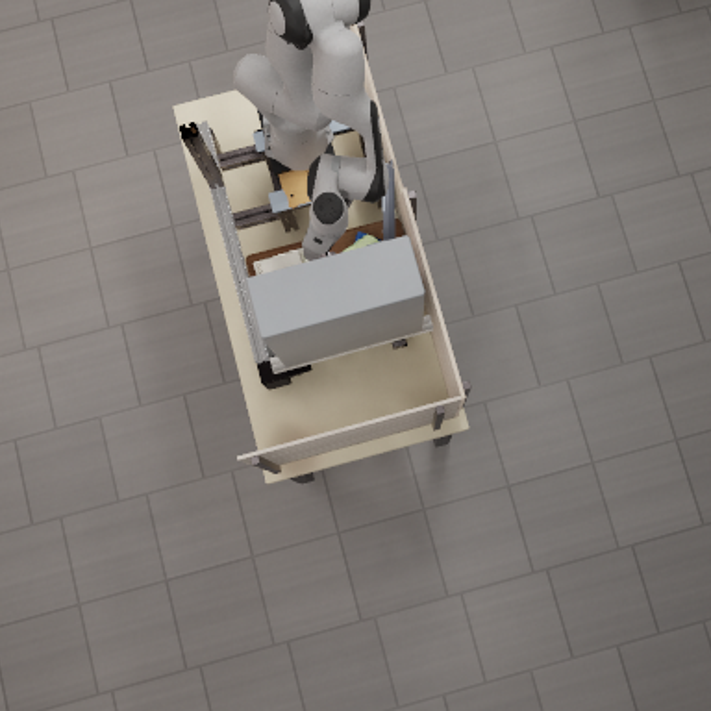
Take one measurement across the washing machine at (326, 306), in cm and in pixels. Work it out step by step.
Real size ≈ 37.6 cm
Edge pixels: (257, 325), (421, 281)
Apparent size = √((421 - 257)² + (325 - 281)²) = 170 px
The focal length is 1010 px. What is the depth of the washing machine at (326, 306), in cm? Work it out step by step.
Distance = focal length × real size / apparent size = 1010 × 37.6 / 170 = 223.4 cm
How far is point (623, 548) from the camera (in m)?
3.467
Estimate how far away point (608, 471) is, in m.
3.512
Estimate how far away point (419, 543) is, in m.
3.474
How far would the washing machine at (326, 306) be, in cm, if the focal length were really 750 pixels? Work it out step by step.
Distance = focal length × real size / apparent size = 750 × 37.6 / 170 = 165.9 cm
